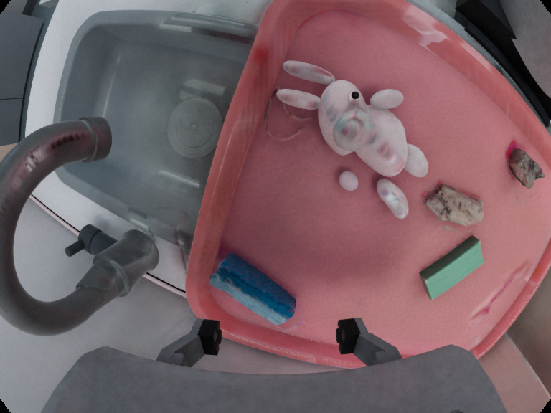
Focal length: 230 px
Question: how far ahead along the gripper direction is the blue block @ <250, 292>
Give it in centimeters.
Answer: 2.9 cm.

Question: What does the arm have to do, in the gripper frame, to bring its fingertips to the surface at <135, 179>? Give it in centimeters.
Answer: 15.1 cm to the left, then 8.5 cm up, then 10.3 cm forward.

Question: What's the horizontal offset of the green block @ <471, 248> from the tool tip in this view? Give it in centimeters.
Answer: 16.1 cm to the right.

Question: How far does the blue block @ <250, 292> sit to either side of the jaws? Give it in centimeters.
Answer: 2.0 cm to the left.

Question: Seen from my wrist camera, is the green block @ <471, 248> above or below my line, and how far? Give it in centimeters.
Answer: 3.9 cm up.

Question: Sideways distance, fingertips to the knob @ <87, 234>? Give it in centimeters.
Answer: 17.0 cm to the left.

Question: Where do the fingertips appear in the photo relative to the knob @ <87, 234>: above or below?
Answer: Below.

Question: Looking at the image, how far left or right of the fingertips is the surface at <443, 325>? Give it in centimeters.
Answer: 18.4 cm to the right.

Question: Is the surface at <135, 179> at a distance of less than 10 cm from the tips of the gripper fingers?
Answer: No.

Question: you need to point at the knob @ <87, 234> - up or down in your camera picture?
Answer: Up.

